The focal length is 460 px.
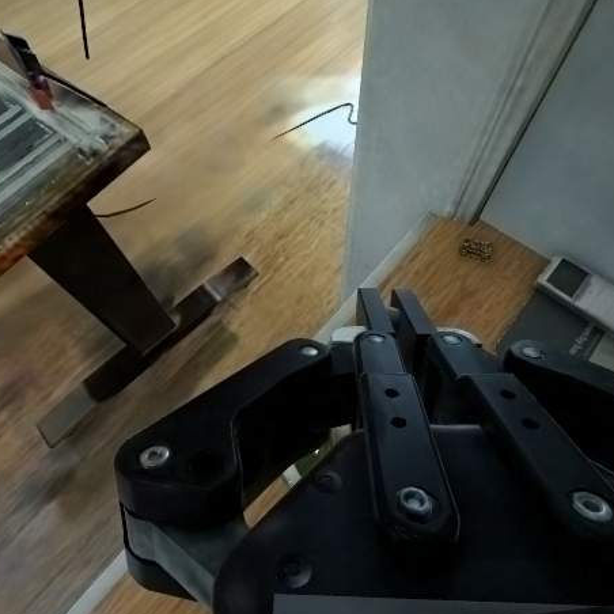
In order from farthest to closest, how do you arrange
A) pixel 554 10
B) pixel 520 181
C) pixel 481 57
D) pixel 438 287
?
pixel 438 287, pixel 520 181, pixel 481 57, pixel 554 10

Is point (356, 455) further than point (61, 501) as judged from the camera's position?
No

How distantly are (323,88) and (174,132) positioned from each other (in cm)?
56.7

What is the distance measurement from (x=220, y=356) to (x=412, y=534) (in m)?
1.19

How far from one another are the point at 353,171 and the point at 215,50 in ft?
4.81

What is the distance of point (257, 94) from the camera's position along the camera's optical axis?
1599 millimetres

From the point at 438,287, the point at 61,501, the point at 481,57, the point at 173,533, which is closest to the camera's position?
the point at 173,533

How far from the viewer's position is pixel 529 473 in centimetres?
7.9

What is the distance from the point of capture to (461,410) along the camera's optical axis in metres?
0.10

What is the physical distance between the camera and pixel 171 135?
152.9cm

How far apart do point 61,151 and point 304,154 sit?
41.49 inches

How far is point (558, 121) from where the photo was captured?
0.36 metres

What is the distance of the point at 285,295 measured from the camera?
1289 mm

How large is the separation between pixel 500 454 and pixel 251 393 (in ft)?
0.16

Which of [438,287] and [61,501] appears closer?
[438,287]

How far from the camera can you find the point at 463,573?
0.07 metres

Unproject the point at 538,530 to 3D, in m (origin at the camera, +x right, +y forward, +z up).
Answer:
(0.035, 0.077, -0.033)

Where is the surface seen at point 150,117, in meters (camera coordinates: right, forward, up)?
(-0.572, 1.564, 0.695)

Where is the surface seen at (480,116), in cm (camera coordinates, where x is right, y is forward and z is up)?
(14.8, 38.3, 16.6)

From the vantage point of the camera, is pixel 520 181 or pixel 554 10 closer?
pixel 554 10

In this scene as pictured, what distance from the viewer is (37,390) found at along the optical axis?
1.19 m

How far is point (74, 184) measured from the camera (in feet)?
1.83

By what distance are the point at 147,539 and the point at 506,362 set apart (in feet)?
0.30
